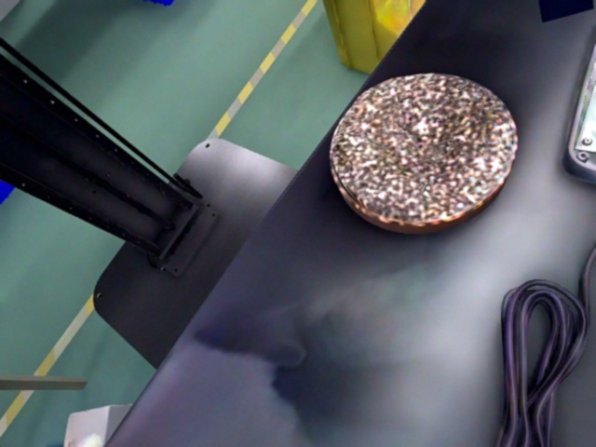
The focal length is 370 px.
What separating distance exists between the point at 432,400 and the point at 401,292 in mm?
71

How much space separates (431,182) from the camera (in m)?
0.267

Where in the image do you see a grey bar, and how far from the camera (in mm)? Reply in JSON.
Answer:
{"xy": [10, 385], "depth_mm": 992}

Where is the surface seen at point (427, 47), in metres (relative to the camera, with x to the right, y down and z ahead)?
(0.122, -0.165, 0.345)

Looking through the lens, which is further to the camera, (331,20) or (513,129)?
(331,20)

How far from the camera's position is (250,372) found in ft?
0.908

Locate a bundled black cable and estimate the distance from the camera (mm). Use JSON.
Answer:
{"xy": [511, 329], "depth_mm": 214}

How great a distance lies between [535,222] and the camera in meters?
0.255

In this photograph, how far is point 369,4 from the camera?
1.059 meters

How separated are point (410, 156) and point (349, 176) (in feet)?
0.165

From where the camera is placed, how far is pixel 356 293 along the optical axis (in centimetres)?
27.5

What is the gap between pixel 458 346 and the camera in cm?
24.0

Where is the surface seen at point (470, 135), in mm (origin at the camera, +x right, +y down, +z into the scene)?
(128, -65, 271)

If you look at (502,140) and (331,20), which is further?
(331,20)

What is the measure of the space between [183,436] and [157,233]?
1.978ft

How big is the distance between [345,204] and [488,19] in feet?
0.720

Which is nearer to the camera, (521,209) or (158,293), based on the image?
(521,209)

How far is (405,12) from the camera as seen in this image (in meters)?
1.007

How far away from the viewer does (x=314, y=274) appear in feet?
0.957
